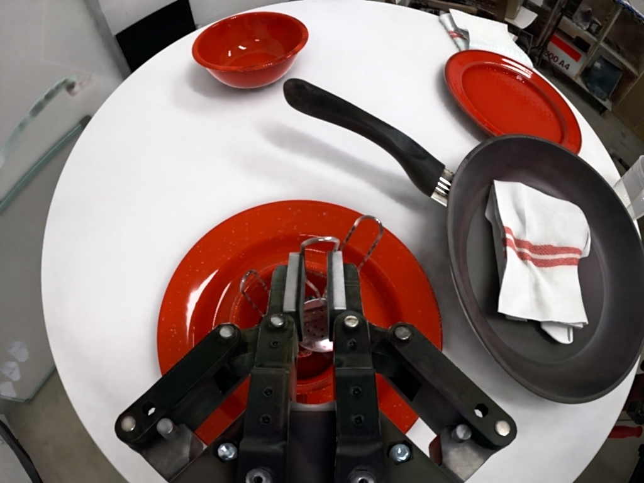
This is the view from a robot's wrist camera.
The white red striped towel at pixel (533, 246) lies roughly 28.5 centimetres from the fingertips.
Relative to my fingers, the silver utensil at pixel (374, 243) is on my right.
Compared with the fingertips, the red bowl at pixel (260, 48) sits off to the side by 9.6 centimetres to the left.
